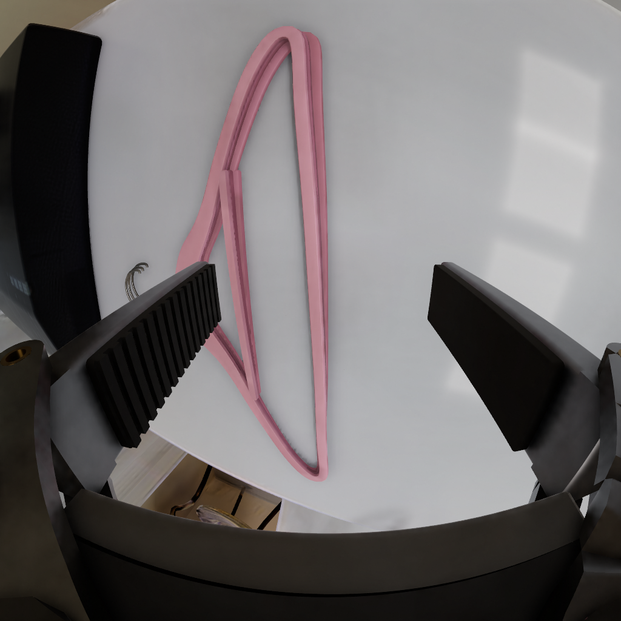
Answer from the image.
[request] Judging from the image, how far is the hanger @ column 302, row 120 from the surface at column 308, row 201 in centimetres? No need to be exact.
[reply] Approx. 5 centimetres.
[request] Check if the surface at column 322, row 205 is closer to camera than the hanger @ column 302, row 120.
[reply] No.
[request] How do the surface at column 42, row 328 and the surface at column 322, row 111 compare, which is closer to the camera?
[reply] The surface at column 322, row 111.
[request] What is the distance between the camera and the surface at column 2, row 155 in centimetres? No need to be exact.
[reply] Approx. 17 centimetres.
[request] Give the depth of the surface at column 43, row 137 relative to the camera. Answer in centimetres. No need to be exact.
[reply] Approx. 19 centimetres.
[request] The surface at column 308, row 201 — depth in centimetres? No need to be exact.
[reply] Approx. 19 centimetres.
